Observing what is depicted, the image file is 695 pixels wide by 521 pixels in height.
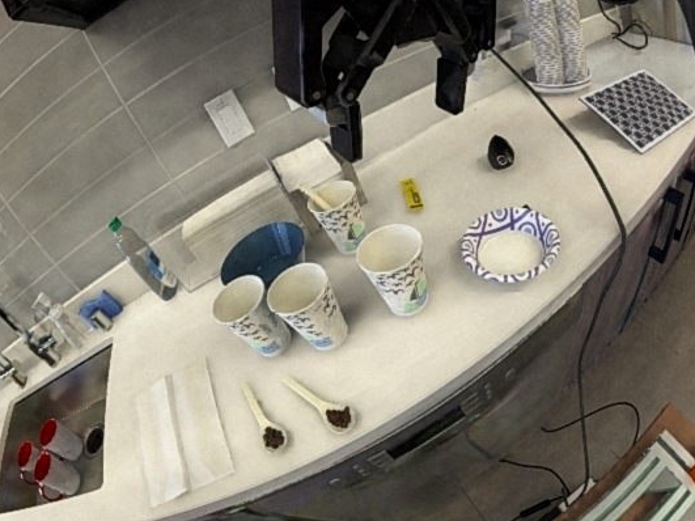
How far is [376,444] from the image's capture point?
1.417ft

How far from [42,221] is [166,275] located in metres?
0.356

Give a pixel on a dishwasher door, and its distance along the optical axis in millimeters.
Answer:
[469,423], 542 millimeters

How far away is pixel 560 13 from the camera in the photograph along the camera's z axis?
25.21 inches

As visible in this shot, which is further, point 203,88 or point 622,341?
point 622,341

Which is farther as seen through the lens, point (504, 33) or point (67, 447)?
point (504, 33)

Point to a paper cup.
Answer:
(376,253)

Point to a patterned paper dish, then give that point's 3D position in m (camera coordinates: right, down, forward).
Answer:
[521, 253], at (0.267, -0.006, 0.495)

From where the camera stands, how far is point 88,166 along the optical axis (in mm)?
611

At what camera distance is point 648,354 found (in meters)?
0.953

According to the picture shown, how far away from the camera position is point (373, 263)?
1.633 feet

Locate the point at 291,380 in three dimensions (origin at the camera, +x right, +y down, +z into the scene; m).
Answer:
(-0.081, 0.176, 0.490)

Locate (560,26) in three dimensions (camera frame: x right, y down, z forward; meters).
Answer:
(0.583, -0.605, 0.670)

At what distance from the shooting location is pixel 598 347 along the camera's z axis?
873mm

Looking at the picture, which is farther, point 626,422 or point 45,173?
point 626,422

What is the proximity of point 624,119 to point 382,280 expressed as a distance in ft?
2.144

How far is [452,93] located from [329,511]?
683 mm

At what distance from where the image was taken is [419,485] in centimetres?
66.0

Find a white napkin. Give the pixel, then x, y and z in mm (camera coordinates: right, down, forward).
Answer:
(194, 448), at (-229, 293, 452)

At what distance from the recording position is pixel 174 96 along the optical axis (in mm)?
619

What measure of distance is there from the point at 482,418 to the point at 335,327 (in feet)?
1.076
